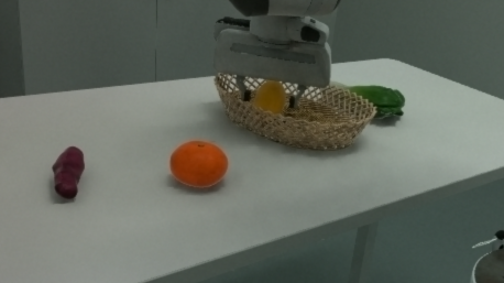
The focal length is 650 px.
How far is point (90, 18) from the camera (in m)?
2.739
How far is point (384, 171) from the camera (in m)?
1.024
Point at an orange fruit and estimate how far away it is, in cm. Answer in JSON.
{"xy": [189, 159], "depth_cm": 84.2}
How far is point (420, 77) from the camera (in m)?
1.610
